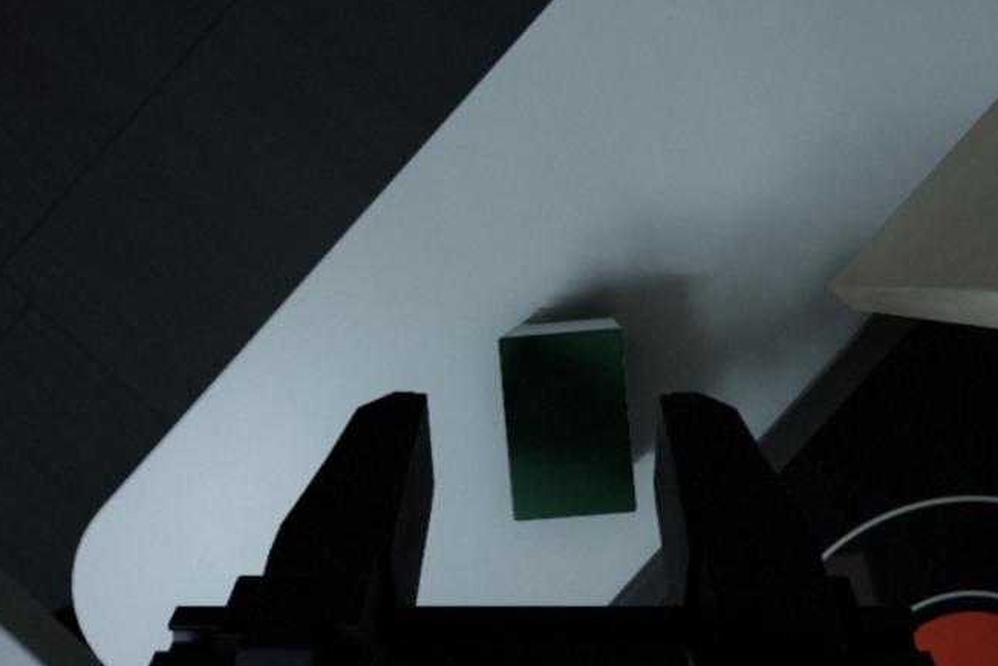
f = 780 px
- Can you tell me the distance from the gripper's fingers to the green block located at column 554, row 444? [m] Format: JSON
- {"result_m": 0.024}
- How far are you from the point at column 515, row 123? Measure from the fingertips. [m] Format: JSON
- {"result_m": 0.094}
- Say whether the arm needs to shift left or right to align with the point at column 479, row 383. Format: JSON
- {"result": "left"}
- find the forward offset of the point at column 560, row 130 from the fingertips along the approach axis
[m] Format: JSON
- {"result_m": 0.088}
